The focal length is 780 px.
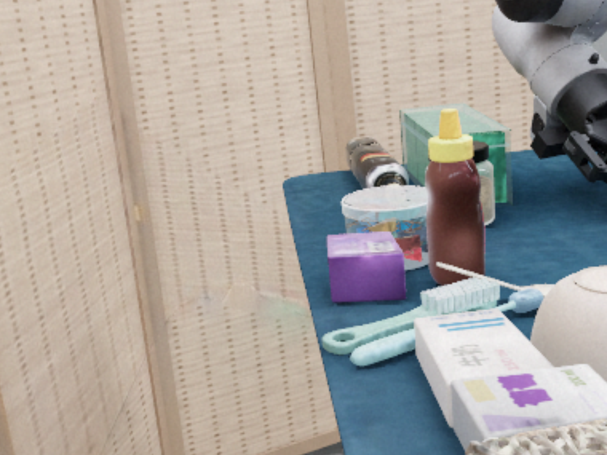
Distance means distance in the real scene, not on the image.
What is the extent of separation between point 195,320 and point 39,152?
0.526 meters

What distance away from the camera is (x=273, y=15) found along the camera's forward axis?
1.501 metres

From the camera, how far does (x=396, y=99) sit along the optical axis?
64.22 inches

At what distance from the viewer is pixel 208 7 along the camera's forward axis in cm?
144.3

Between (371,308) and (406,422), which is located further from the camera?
(371,308)

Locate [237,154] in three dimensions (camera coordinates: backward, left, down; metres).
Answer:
(-1.533, 0.132, -0.146)

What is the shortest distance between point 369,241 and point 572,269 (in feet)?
0.649

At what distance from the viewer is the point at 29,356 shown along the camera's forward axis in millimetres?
1172

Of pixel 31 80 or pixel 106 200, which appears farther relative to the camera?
pixel 106 200

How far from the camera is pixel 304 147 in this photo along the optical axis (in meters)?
1.592

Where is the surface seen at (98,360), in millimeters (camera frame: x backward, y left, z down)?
(-1356, 360, 232)

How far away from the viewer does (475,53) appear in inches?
64.97

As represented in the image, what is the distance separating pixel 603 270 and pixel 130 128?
100.9 centimetres

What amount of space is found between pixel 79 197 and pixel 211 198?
306 millimetres

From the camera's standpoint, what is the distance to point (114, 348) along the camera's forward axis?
1.407 metres

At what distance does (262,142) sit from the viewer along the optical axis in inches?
61.06
